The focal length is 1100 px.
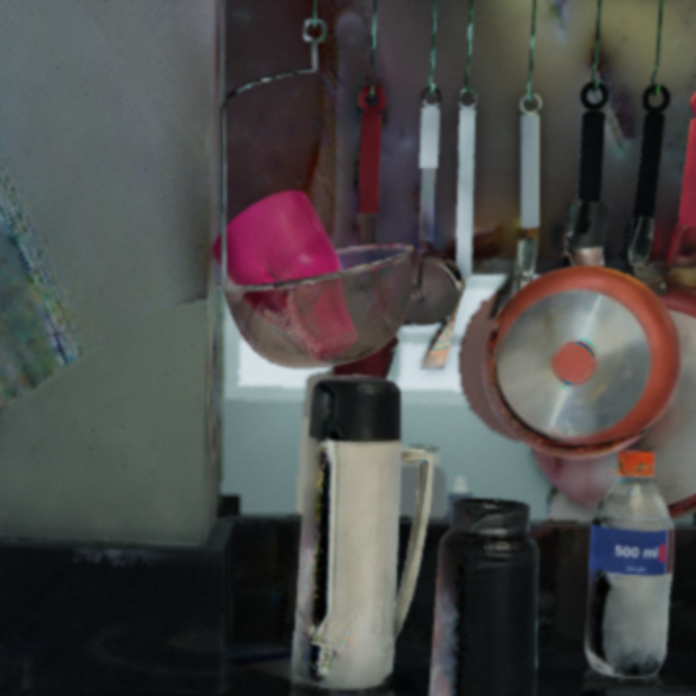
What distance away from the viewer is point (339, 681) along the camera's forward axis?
0.875 metres

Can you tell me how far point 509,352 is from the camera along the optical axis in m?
0.957

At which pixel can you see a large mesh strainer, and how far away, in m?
(321, 333), 0.861 m

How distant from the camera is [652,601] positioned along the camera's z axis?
942mm

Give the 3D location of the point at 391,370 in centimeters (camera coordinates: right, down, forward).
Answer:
(4.1, 2.3, 104.1)

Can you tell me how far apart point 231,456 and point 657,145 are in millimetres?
468

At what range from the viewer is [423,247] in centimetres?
100.6

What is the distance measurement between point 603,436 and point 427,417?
0.579 feet

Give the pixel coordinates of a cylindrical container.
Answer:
(493, 601)

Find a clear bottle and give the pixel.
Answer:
(626, 605)

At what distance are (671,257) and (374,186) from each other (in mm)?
274

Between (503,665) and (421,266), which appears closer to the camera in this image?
(503,665)

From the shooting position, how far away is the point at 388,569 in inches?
35.19

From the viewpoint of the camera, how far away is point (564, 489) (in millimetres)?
1035

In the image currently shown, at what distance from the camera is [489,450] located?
104.6 cm

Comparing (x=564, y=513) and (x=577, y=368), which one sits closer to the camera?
(x=577, y=368)

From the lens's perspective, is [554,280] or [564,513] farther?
[564,513]

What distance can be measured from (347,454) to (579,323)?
0.227 metres

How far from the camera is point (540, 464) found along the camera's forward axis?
1.042 metres

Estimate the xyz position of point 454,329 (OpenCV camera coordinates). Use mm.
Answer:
(99, -15, 1044)
